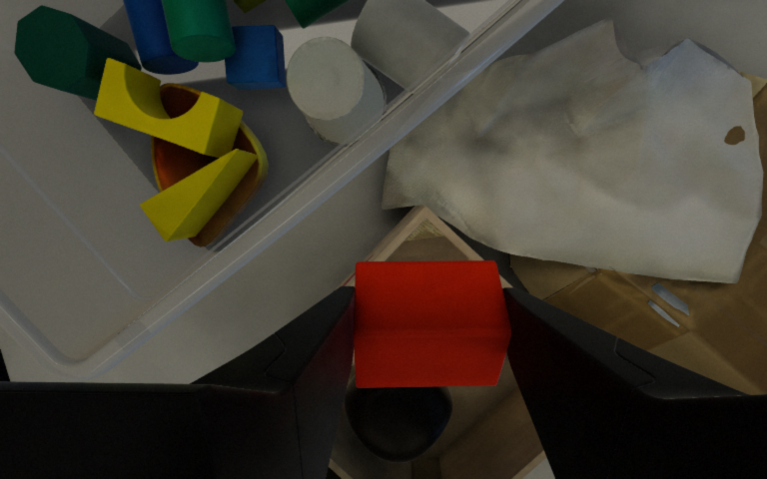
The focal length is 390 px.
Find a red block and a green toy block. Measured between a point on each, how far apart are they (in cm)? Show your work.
Red block: pixel (427, 336), depth ≈ 9.7 cm
Green toy block: pixel (50, 36), depth ≈ 19.3 cm
Offset across the image ≈ 21.9 cm
Depth offset = 19.3 − 9.7 = 9.6 cm
Straight-line distance = √(offset across the image² + depth offset²) = √(21.9² + 9.6²) = 23.9 cm
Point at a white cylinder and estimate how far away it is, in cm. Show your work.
Location: (328, 82)
Edge pixels: (300, 111), (362, 60)
Size in pixels = √((362 − 300)² + (111 − 60)²) = 80 px
True size ≈ 3.7 cm
Depth = focal length × true size / size in pixels = 390 × 3.7 / 80 = 18.0 cm
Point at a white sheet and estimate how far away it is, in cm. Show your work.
Location: (493, 166)
Edge pixels: (563, 262), (600, 21)
Size in pixels = √((600 − 563)² + (262 − 21)²) = 244 px
True size ≈ 10.4 cm
Depth = focal length × true size / size in pixels = 390 × 10.4 / 244 = 16.6 cm
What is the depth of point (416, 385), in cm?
10.9
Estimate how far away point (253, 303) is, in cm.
25.2
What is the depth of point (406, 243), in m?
0.24
